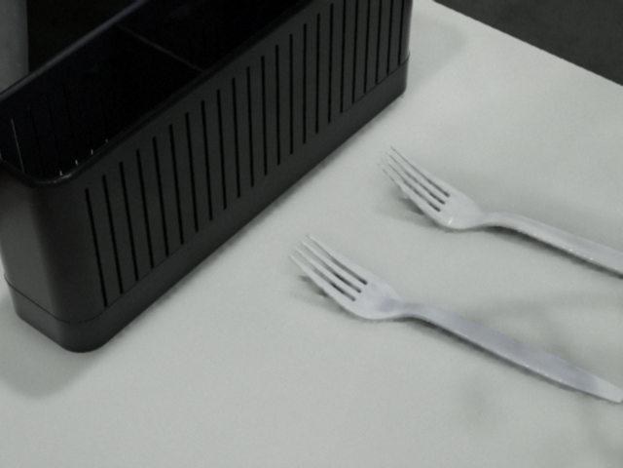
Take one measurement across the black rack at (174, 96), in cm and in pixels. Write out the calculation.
Physical span ~ 10.7 cm
Edges: (110, 19), (250, 189)
Span in pixels = sqrt((250 - 110)**2 + (189 - 19)**2) = 220 px
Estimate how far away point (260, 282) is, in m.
0.616
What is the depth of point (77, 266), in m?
0.549
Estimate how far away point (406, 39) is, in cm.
68.2
